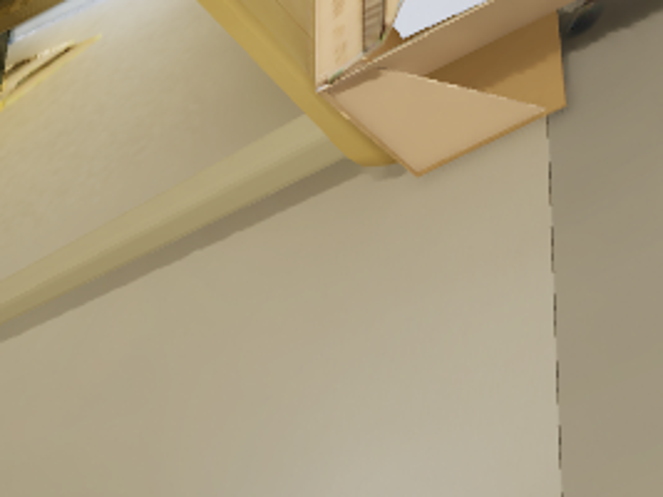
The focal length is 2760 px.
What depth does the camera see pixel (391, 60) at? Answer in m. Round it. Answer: 3.3 meters
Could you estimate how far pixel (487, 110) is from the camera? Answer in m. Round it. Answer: 3.4 meters
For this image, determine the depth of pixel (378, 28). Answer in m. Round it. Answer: 3.3 meters
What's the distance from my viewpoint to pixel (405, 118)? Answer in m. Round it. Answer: 3.4 meters
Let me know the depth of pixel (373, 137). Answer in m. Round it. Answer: 3.4 meters
